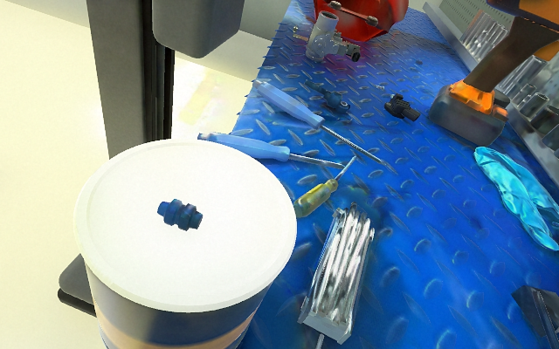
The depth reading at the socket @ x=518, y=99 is 59.1 centimetres.
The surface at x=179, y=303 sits 11.5 centimetres from the camera.
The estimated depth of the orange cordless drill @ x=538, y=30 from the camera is 39.8 centimetres.
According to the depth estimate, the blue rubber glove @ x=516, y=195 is 40.3 centimetres from the camera.
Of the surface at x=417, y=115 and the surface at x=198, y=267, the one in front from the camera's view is the surface at x=198, y=267.
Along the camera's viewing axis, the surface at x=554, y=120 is 49.7 centimetres out.
